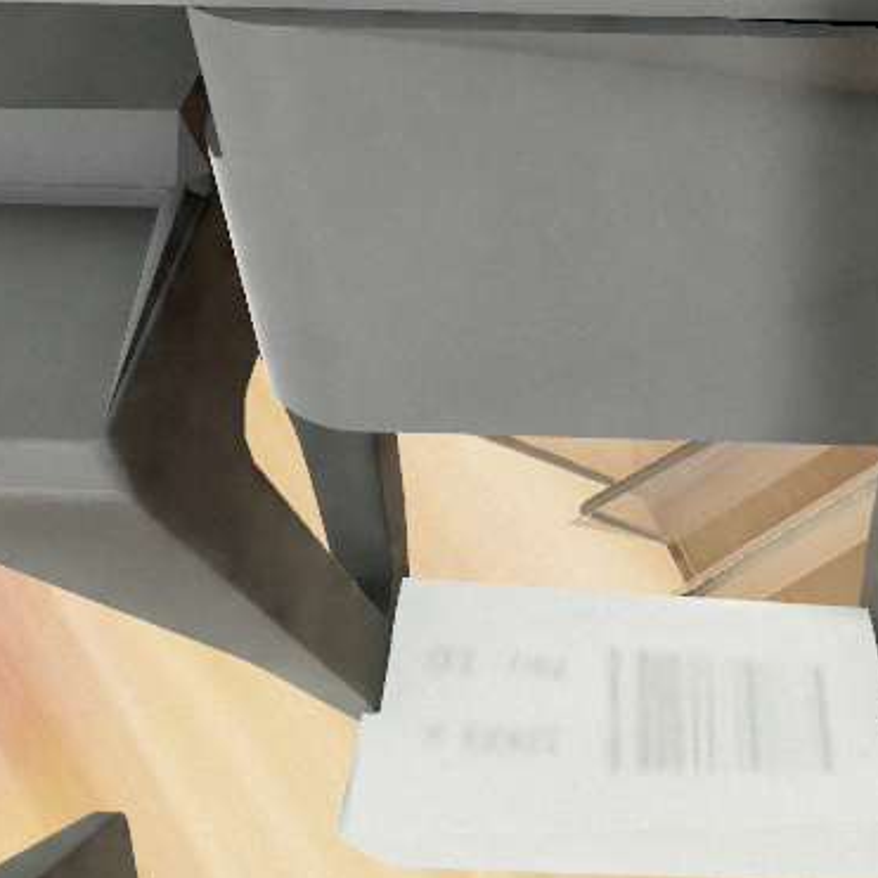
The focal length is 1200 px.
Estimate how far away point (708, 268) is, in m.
0.06
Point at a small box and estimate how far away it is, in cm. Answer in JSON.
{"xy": [699, 722], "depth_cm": 12.3}
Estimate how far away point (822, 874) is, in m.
0.12
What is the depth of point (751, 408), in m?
0.06
